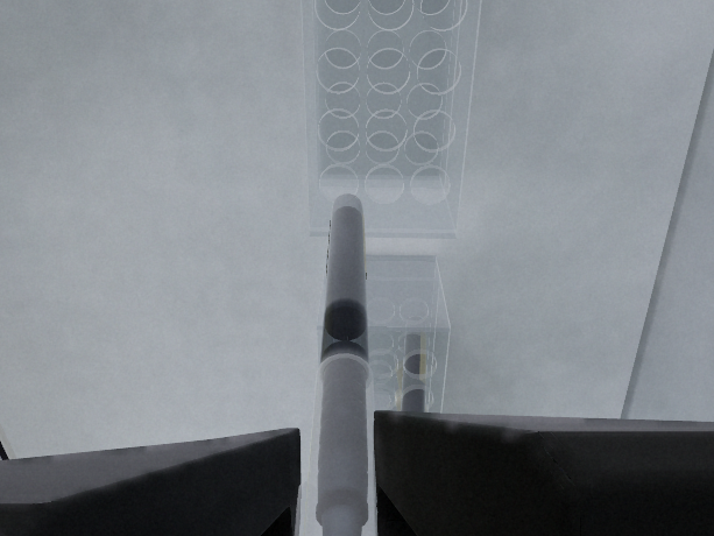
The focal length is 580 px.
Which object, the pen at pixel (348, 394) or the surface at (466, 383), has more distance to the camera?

The surface at (466, 383), it's more distant.

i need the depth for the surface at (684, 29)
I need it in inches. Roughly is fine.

Roughly 8 in from the viewpoint.

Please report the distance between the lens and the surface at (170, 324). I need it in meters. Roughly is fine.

0.28 m, roughly.

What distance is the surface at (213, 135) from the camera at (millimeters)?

236 mm from the camera.

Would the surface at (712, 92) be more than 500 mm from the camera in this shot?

No.

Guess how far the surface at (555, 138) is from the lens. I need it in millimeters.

The camera is 234 mm from the surface at (555, 138).

